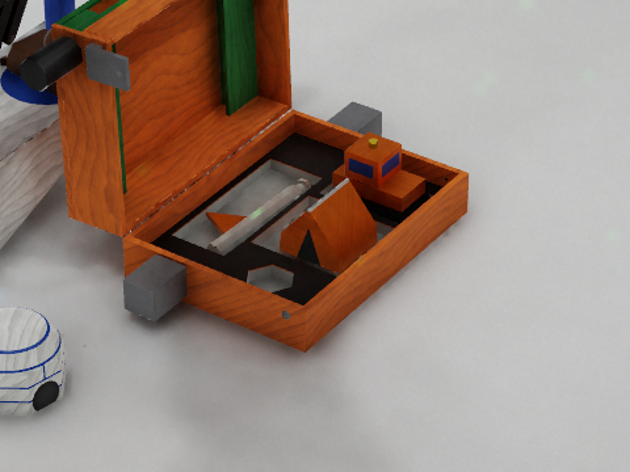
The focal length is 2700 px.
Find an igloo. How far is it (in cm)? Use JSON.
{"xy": [11, 382], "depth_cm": 100.0}
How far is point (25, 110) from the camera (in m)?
1.107
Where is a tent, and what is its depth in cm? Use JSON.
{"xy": [339, 231], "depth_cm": 107.2}
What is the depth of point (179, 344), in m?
1.045
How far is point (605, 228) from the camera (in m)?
1.104
